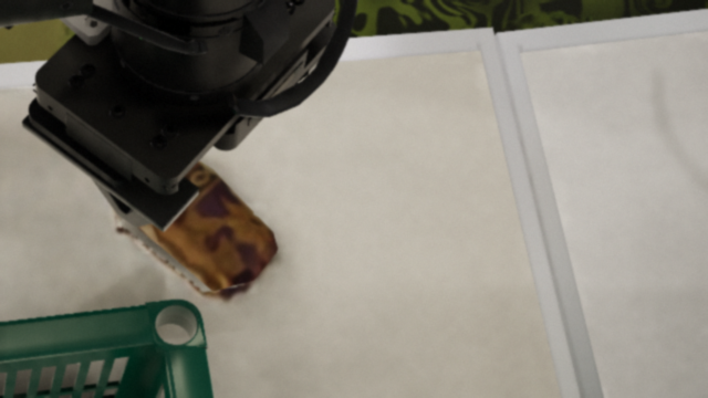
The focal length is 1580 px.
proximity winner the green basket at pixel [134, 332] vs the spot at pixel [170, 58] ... spot at pixel [170, 58]
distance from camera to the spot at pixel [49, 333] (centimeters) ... 61.6
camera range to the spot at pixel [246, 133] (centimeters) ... 59.0
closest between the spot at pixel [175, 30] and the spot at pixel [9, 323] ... spot at pixel [175, 30]
